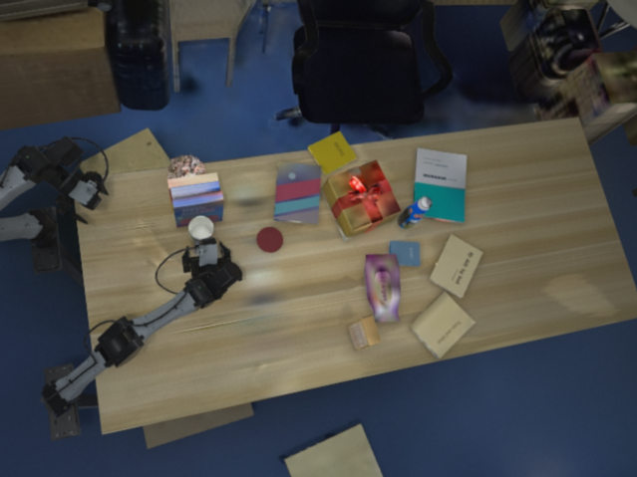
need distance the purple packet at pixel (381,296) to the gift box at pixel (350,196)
34 centimeters.

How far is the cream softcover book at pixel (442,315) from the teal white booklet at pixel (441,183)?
48 centimeters.

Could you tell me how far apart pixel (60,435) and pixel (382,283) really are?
108 centimeters.

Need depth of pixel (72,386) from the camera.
157 centimeters.

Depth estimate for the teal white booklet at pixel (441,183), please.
213 centimeters.

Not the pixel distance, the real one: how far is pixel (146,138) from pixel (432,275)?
123 centimeters.

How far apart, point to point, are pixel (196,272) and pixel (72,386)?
46 centimeters.

